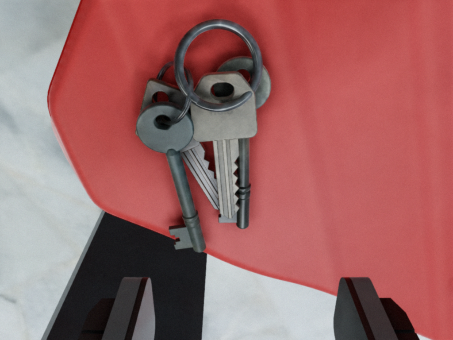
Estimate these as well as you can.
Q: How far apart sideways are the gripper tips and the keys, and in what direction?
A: 0.009 m to the left
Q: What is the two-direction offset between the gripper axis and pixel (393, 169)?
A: 0.065 m to the right, then 0.005 m up
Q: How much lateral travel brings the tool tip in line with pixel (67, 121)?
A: 0.068 m to the left
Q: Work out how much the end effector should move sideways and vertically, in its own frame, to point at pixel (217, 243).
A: 0.009 m to the left, then 0.034 m down
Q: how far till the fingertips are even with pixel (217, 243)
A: 0.074 m
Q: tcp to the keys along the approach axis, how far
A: 0.061 m
